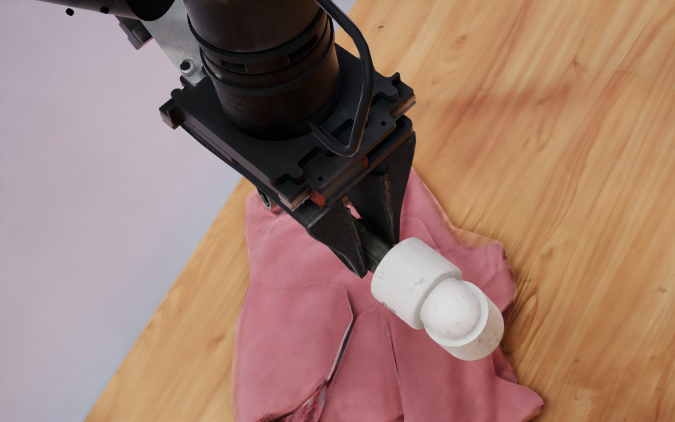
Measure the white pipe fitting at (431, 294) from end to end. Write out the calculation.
Physical size ≈ 7.3 cm
Opposite edges: (384, 256), (496, 347)
Size in pixels = √((496 − 384)² + (347 − 256)²) = 144 px
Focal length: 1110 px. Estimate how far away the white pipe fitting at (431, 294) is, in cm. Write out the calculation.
Depth = focal length × physical size / size in pixels = 1110 × 7.3 / 144 = 56.3 cm
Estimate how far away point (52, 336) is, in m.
0.904
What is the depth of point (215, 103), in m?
0.519
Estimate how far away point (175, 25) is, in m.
0.541
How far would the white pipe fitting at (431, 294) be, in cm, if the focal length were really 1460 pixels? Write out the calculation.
Depth = focal length × physical size / size in pixels = 1460 × 7.3 / 144 = 74.0 cm
